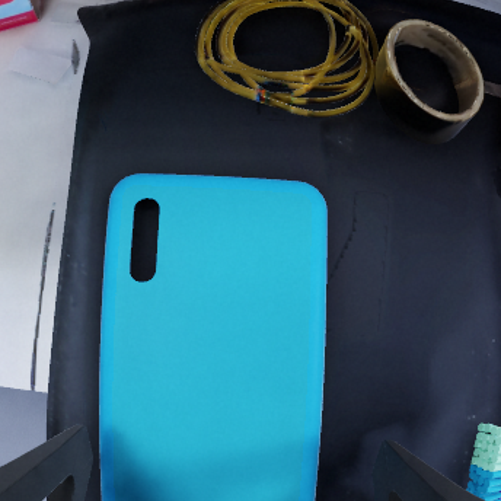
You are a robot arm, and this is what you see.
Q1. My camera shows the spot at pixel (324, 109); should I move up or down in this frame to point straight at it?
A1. Up

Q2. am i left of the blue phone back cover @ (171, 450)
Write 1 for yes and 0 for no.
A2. 0

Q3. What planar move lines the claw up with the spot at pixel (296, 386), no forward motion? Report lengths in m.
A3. 0.018 metres to the right, 0.011 metres up

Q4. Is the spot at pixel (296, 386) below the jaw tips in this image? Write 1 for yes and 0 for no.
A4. 0

